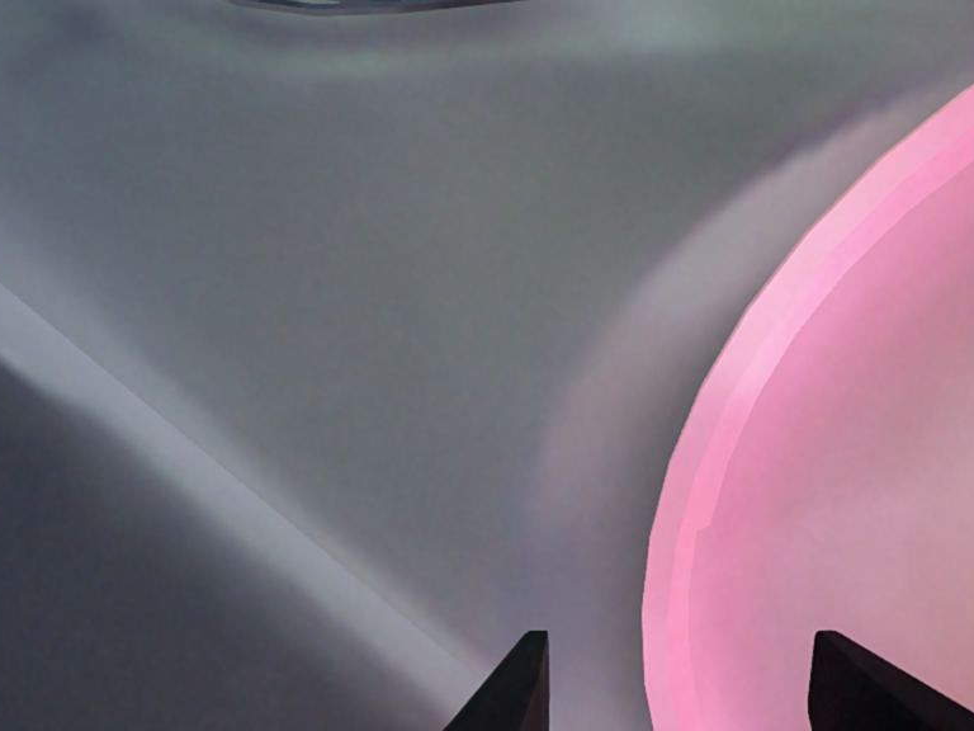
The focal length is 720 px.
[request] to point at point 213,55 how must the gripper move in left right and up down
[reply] Left by 8.2 cm; up by 8.7 cm
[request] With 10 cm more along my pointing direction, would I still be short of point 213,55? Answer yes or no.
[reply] No
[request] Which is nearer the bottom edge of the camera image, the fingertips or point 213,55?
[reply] The fingertips
